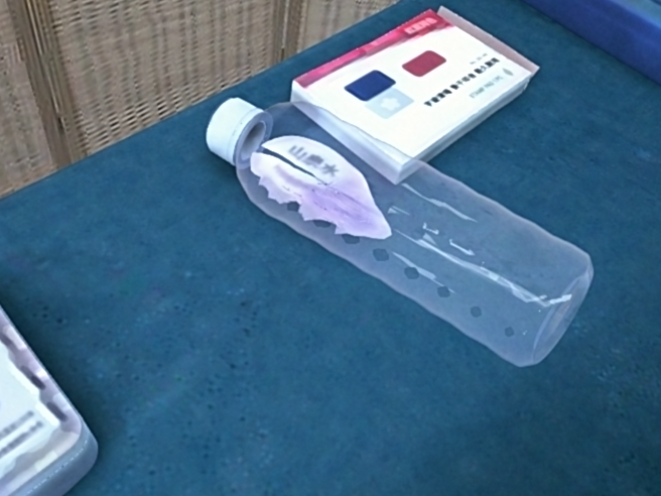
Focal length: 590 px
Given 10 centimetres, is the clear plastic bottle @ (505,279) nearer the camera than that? no
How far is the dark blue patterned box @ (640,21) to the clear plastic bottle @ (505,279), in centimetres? 27.9 centimetres
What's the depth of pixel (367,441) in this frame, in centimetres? It's about 23.8 centimetres away.
